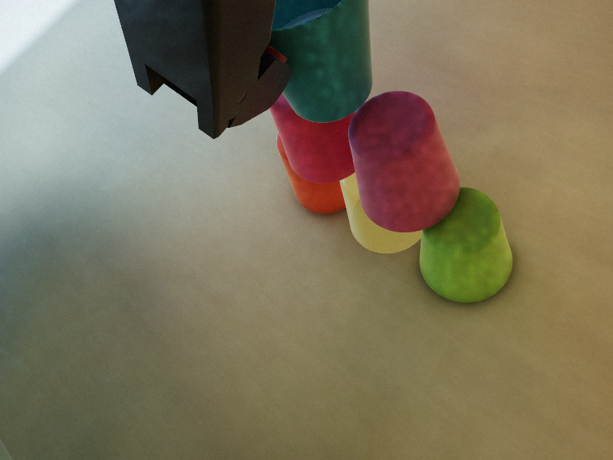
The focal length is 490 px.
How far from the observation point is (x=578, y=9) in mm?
500

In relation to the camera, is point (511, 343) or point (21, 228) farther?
point (21, 228)

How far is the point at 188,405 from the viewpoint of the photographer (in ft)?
1.487

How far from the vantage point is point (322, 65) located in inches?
10.22

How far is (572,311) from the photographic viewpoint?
0.384 m

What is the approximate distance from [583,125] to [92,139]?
0.574 m

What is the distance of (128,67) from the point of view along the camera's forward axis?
0.698 metres

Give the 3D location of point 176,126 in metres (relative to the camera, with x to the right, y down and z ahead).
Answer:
(-0.161, -0.129, 0.615)

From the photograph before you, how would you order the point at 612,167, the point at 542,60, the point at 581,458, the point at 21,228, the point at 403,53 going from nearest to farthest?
1. the point at 581,458
2. the point at 612,167
3. the point at 542,60
4. the point at 403,53
5. the point at 21,228

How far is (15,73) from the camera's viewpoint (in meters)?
0.786

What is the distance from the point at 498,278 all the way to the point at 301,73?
0.235 meters

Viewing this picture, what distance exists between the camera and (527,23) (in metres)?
0.512

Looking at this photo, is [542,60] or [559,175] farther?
[542,60]

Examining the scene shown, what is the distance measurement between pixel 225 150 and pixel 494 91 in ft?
0.969

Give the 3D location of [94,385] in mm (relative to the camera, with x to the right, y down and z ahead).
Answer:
(-212, 155, 494)

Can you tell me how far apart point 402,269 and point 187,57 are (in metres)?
0.323

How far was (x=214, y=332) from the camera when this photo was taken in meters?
0.476
